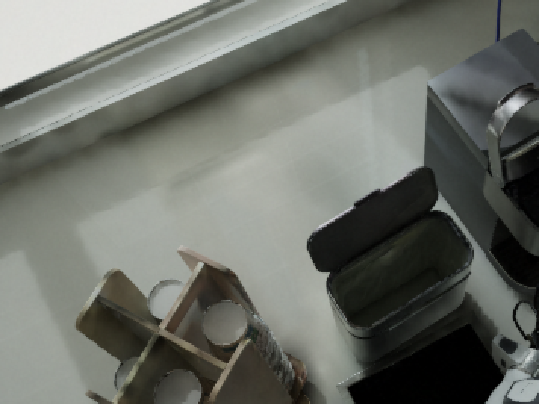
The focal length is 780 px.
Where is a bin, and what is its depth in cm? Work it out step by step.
Position in the image: (408, 244)
Opposite edges: (328, 299), (459, 229)
Span in the image = √((459 - 328)² + (299 - 229)²) = 149 px
Actual span ≈ 24.6 cm
Distance from the camera = focal length · actual span / span in the image = 780 · 24.6 / 149 = 128.8 cm
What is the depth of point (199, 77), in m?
1.646
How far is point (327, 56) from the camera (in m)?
1.725
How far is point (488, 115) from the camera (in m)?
1.262
